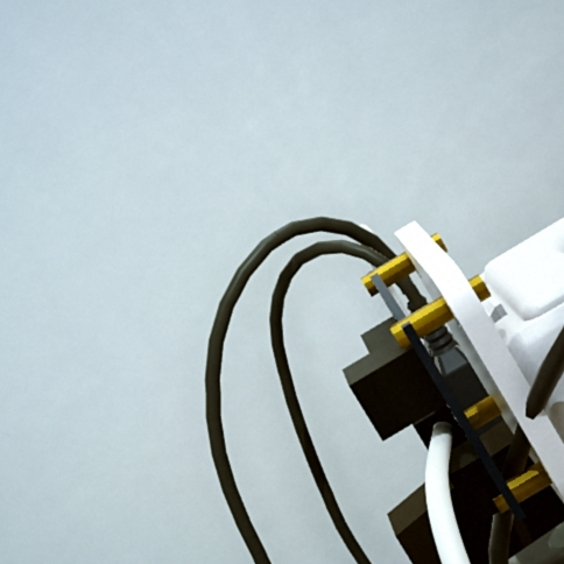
Okay, the spot at column 211, row 517 versus the spot at column 464, row 358: which one's closer to the camera? Return JSON.
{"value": "spot at column 464, row 358"}
How far into the scene is the spot at column 100, row 112, counting from the camera? Use centimetres. Roughly is fine. Return JSON.
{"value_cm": 44}
Find which of the spot at column 382, row 496 and the spot at column 467, row 338 lies farther from the camera. Return JSON.
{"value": "spot at column 382, row 496"}
Give me the range from the camera to the spot at column 189, row 479. Use centimetres. Roughly is fine. Return JSON.
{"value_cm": 47}
The spot at column 50, row 162 is how far from the camera? Use centimetres. Roughly is fine. Return JSON.
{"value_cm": 44}
Estimate how far the spot at column 50, row 162 lies from the spot at column 189, row 479 in the physical scene. Use centimetres. Roughly is fine. Return JSON.
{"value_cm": 11}
